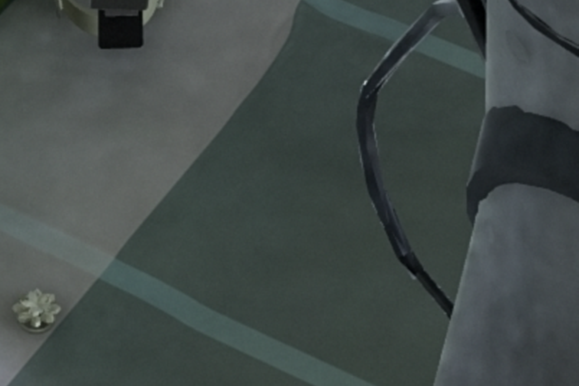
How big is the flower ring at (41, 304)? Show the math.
True size: about 2.0 cm
Edge pixels: (31, 290), (44, 332)
Apparent size = sqrt((44 - 31)^2 + (332 - 290)^2) = 44 px
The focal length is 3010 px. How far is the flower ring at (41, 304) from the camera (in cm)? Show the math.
Depth = focal length * true size / apparent size = 3010 * 2.0 / 44 = 136.8 cm
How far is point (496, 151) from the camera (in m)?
0.717
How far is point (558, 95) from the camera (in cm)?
68.8
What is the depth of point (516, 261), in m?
0.731
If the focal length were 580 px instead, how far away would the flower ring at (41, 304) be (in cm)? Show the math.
Depth = focal length * true size / apparent size = 580 * 2.0 / 44 = 26.4 cm
